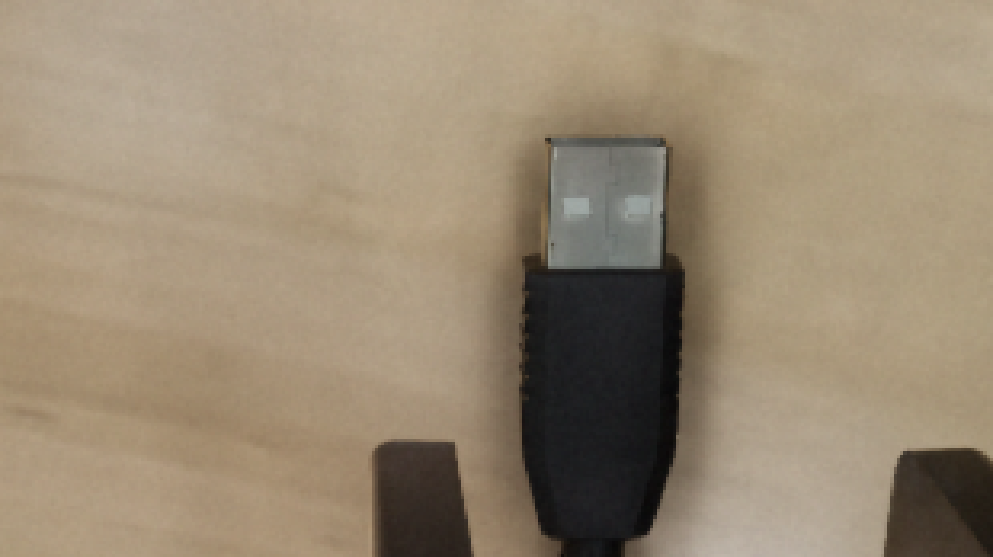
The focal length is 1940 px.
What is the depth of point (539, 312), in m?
0.195
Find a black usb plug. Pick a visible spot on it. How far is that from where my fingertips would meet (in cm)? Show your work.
Where the fingertips would meet: at (661, 534), depth ~ 16.7 cm
Black usb plug: at (632, 363), depth ~ 19.7 cm
Forward = object depth - fingertip depth = 19.7 - 16.7 = 3.0 cm
Right of the fingertips ~ 0.2 cm
Down from the fingertips ~ -1.5 cm
Distance = sqrt(forward**2 + right**2 + down**2) = sqrt(3.0**2 + 0.2**2 + (-1.5)**2) = 3.4 cm
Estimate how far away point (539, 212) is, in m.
0.200
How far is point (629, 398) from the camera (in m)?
0.198
